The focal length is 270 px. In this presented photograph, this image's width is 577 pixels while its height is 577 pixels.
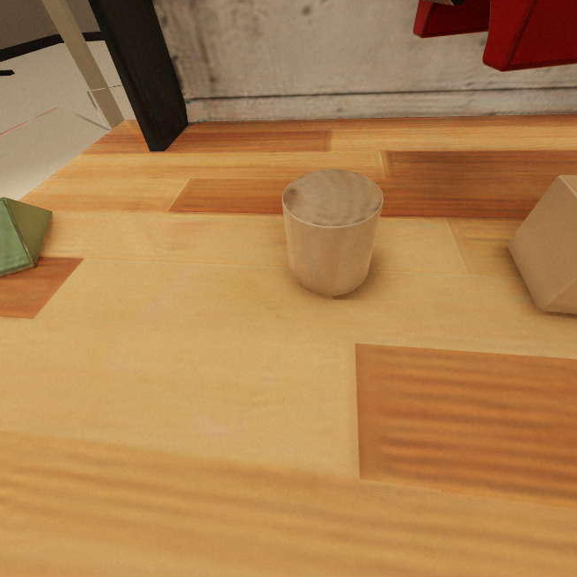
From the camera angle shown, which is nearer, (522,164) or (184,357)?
(184,357)

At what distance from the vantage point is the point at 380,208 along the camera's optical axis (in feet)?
0.225

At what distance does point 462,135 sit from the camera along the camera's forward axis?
15.0cm

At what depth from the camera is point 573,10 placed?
0.056 metres

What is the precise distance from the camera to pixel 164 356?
82 millimetres

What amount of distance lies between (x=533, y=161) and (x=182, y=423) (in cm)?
19.0

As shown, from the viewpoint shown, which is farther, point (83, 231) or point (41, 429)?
point (83, 231)

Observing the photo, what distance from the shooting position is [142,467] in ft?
0.217

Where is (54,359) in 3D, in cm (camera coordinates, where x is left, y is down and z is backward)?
(7.1, 2.1, -8.5)

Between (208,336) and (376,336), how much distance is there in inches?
2.02

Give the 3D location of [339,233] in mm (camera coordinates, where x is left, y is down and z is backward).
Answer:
(-13, -14, -67)

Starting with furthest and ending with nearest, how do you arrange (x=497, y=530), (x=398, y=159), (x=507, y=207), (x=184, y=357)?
(x=398, y=159)
(x=507, y=207)
(x=184, y=357)
(x=497, y=530)

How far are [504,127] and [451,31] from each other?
9.0 centimetres

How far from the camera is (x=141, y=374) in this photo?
0.261 feet

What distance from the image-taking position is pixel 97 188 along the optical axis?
14.4 centimetres

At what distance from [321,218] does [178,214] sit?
84 mm

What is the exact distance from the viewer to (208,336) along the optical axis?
0.278 feet
